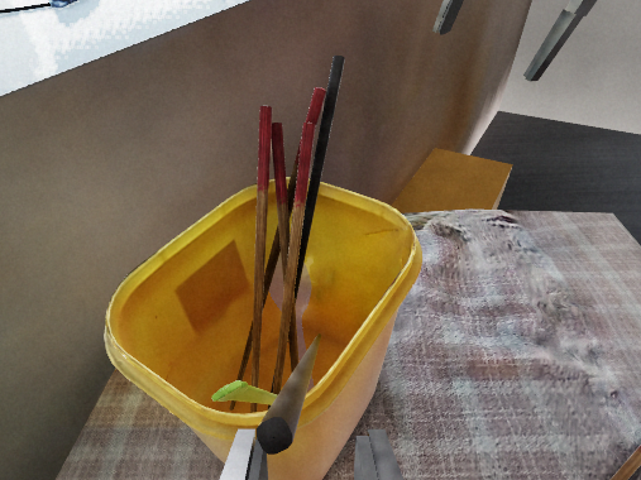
Operator: After a 80 millimetres push forward along its pointing axis, is the end effector still shy of the red end wooden chopstick at pixel 262,166?
1. Yes 2. No
Robot: 1
Operator: Is 100 millimetres more than the distance from the fingertips to the spot at pixel 417,444?
1. Yes 2. No
Robot: 2
Operator: How far do I shift left or right to line up with the red end wooden chopstick at pixel 262,166?
1. right 27 millimetres 2. left 27 millimetres
Robot: 2
